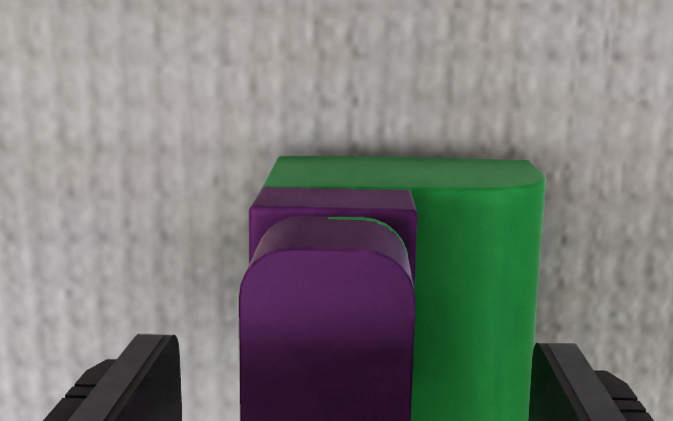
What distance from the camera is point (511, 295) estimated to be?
6.61 inches

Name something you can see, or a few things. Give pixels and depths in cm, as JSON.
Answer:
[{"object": "purple block", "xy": [307, 302], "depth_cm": 12.4}]

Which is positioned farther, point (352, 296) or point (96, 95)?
point (96, 95)

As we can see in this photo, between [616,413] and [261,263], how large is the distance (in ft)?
0.188

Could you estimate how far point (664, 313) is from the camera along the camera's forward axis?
204 millimetres

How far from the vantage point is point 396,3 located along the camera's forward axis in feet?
0.615

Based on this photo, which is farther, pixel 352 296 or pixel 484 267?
pixel 484 267

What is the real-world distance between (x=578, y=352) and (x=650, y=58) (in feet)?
0.286

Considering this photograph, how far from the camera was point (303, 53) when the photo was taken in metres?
0.191

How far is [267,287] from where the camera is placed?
0.124m

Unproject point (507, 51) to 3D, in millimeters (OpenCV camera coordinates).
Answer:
(41, -38, 189)

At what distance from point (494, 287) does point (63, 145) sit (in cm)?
11.1

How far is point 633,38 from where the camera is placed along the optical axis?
0.617ft

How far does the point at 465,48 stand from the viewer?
0.190 meters

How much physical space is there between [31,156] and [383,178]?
9.2 centimetres

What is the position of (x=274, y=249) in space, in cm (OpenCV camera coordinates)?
(-1.0, 0.6, 12.3)

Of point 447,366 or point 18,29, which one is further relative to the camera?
point 18,29

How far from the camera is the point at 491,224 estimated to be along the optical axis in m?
0.162
